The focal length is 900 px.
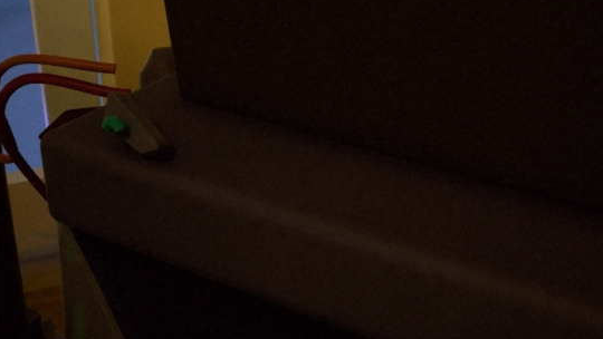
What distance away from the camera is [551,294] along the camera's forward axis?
0.252 meters

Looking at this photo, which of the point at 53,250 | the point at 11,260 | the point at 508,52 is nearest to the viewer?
the point at 508,52

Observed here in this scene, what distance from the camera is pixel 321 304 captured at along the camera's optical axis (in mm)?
296

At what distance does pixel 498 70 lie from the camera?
28.2 centimetres

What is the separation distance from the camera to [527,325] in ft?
0.839

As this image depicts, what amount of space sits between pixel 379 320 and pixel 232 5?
0.414ft

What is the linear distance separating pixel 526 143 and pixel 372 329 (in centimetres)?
7.9

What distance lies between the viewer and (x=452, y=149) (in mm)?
308

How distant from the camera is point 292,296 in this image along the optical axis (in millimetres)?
302

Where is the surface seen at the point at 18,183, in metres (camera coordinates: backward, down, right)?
(-1.069, 0.016, -0.333)

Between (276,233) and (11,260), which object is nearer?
(276,233)

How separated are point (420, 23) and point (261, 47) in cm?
6.8

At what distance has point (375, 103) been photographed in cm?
31.6

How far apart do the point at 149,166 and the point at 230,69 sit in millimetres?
53

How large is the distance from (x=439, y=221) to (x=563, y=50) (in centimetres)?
6.6

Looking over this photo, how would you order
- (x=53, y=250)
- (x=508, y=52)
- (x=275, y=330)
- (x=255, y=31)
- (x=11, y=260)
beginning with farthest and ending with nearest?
(x=53, y=250)
(x=11, y=260)
(x=255, y=31)
(x=275, y=330)
(x=508, y=52)

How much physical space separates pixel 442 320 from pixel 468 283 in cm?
1.7

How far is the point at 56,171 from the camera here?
342 mm

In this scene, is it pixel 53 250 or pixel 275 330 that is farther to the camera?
pixel 53 250

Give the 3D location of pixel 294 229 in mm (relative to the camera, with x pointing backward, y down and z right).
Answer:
(-290, 19, -2)

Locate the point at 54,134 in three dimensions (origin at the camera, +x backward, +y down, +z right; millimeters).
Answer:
(-341, -13, -93)

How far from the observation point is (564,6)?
25.8 centimetres

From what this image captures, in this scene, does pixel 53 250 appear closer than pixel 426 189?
No
